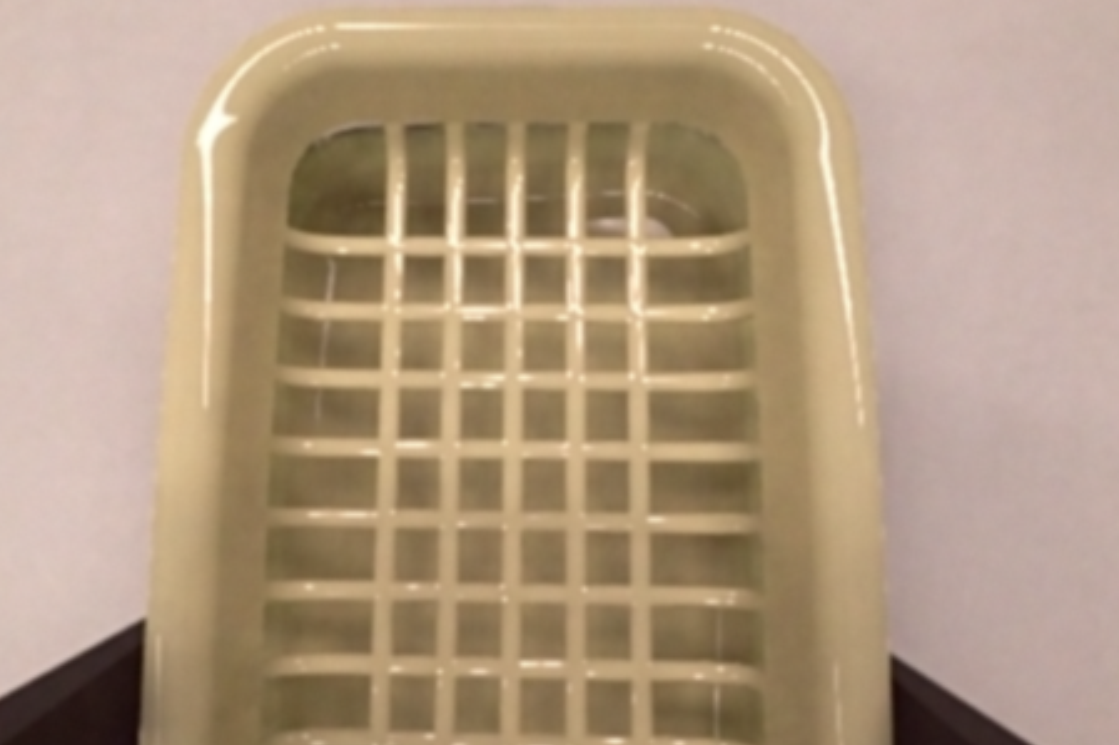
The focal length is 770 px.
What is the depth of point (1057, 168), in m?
0.14
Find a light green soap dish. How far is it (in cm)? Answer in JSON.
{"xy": [631, 61], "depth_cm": 9.8}
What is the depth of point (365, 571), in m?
0.14
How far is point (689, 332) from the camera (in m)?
0.14
